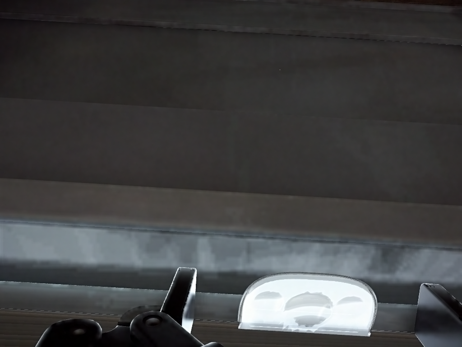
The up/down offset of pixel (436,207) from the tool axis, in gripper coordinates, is 1.1 inches up.
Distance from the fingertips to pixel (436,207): 3.0 inches.
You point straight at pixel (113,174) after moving 4.2 inches to the left and 1.2 inches up.
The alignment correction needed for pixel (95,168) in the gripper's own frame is 4.7 inches to the left and 1.3 inches up.
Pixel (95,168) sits 6.2 inches from the gripper's fingertips.
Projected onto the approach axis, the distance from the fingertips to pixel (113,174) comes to 3.6 inches.
